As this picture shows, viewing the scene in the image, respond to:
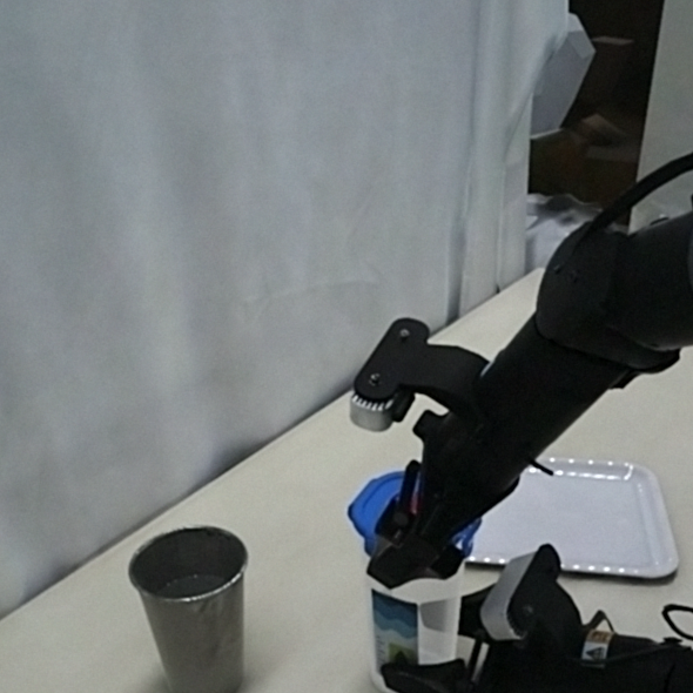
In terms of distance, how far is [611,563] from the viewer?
30.26 inches

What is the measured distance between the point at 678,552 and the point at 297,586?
36.6 cm

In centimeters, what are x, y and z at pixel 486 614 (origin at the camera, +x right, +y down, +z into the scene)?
(9.1, 17.5, 52.5)

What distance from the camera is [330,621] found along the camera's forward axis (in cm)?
70.7

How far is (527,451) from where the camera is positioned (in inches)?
18.40

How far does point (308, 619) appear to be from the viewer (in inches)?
27.96

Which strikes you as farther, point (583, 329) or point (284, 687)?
point (284, 687)

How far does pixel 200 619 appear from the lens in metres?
0.572

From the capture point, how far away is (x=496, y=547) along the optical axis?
793mm

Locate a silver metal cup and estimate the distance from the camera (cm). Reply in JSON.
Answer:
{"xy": [188, 600], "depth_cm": 55.7}

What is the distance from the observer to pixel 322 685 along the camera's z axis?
0.641 metres

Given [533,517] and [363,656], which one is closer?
[363,656]

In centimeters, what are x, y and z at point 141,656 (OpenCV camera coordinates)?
(-17.4, 26.3, 67.4)

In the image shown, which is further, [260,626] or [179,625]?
[260,626]

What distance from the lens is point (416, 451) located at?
96.3 centimetres

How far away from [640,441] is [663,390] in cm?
14.0

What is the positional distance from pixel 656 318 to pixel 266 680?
0.448 metres

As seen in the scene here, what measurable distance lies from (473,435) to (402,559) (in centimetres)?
10.2
